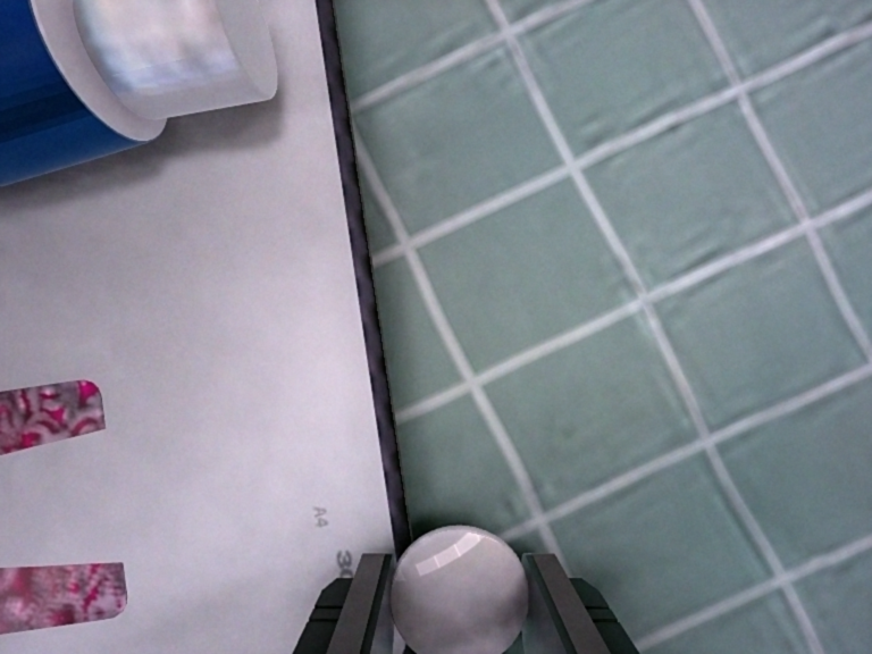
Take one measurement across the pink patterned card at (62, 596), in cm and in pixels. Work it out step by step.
True size: about 1.4 cm
Opposite edges: (61, 565), (64, 625)
Size in pixels = sqrt((64 - 61)^2 + (625 - 565)^2) = 60 px
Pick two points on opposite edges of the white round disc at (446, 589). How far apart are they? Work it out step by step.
True size: about 2.9 cm
Opposite edges: (390, 589), (527, 589)
Size in pixels = 527 - 390 = 137 px
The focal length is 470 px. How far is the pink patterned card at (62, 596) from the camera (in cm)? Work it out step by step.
Depth = focal length * true size / size in pixels = 470 * 1.4 / 60 = 11.0 cm
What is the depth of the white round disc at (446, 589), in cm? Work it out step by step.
Depth = focal length * true size / size in pixels = 470 * 2.9 / 137 = 9.9 cm
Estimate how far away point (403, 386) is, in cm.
11.9
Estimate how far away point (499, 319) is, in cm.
11.9
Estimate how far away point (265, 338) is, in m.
0.11
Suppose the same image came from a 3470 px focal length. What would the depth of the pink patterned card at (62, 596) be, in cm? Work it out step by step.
Depth = focal length * true size / size in pixels = 3470 * 1.4 / 60 = 81.0 cm
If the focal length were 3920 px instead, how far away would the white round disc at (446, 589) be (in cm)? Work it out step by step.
Depth = focal length * true size / size in pixels = 3920 * 2.9 / 137 = 83.0 cm
